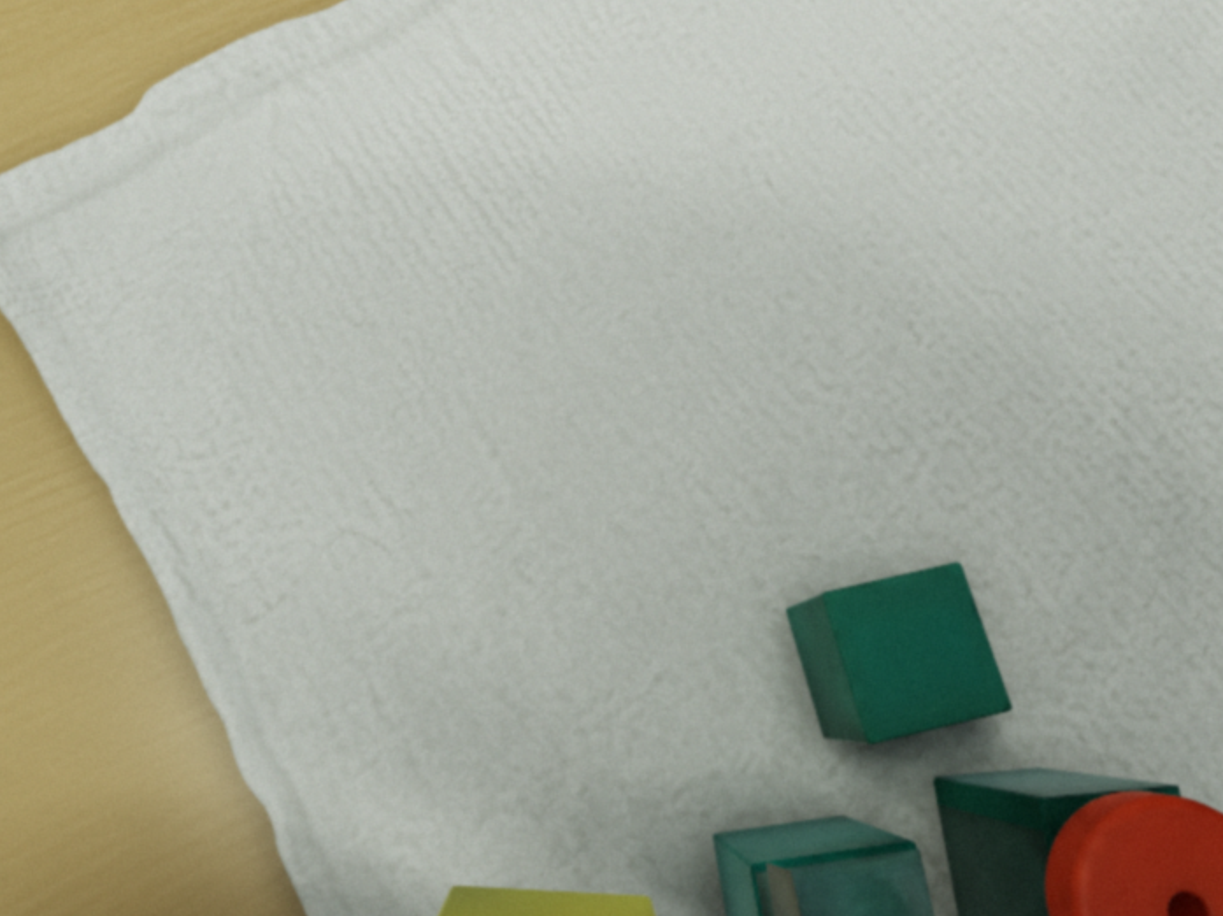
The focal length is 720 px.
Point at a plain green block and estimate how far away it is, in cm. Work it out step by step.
Position in the image: (927, 634)
Opposite edges: (878, 579), (917, 733)
Apparent size = √((917 - 878)² + (733 - 579)²) = 159 px
Physical size ≈ 3.1 cm
Depth = focal length · physical size / apparent size = 720 · 3.1 / 159 = 14.0 cm
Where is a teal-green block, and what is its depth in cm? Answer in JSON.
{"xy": [823, 878], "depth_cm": 13.0}
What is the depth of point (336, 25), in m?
0.208
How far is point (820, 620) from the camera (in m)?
0.153
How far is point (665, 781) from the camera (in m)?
0.167
